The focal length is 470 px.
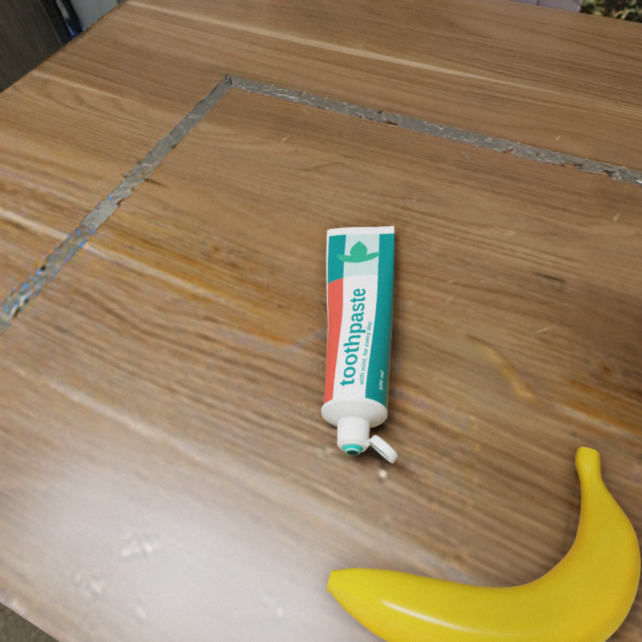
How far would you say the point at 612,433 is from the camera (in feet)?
0.951

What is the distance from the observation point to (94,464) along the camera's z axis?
0.292 meters

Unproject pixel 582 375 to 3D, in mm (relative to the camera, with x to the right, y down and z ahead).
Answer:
(173, 36, 311)

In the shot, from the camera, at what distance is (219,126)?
0.463 metres

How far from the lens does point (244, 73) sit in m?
0.510

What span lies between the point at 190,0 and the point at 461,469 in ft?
2.099

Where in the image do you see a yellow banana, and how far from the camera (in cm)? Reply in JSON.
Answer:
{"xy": [405, 614], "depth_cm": 21.7}

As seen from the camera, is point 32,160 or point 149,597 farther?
point 32,160

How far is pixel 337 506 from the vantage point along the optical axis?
274 millimetres

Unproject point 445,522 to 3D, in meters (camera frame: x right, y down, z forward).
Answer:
(0.070, 0.114, 0.267)

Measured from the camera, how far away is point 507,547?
0.851 ft

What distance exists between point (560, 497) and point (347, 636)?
5.56 inches

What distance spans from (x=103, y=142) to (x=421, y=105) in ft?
1.029

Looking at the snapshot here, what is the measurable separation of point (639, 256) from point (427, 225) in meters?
0.161

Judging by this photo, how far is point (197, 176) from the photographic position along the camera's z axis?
16.79 inches

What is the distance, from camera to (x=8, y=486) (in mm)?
287

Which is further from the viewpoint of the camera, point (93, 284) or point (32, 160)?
point (32, 160)

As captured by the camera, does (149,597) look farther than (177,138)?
No
